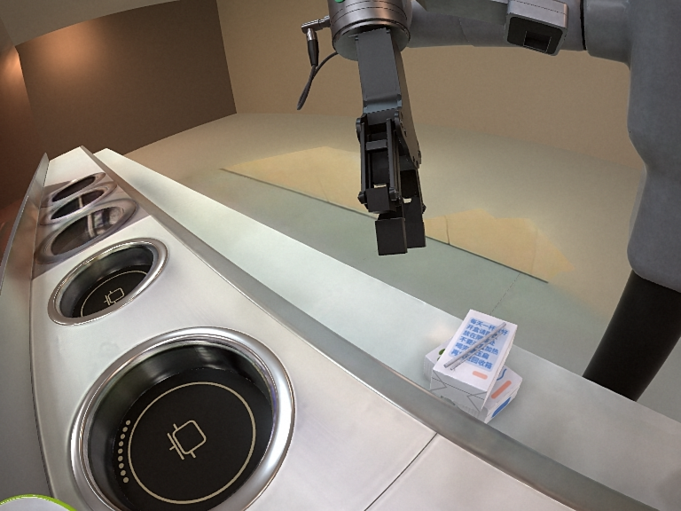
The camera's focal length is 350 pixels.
Q1. Camera distance of the black burner at (218,427)?
[1] 23.5 inches [2] 11.9 inches [3] 46.2 inches
A1. 2

Q2. How do pixel (392,113) and the milk carton at (482,334) compare, which is closer to the camera?
[1] pixel (392,113) [2] the milk carton at (482,334)
A2. 1

Q3. So is pixel (144,457) further from the camera than 8 inches, would you say?
[1] No [2] Yes
A3. 2

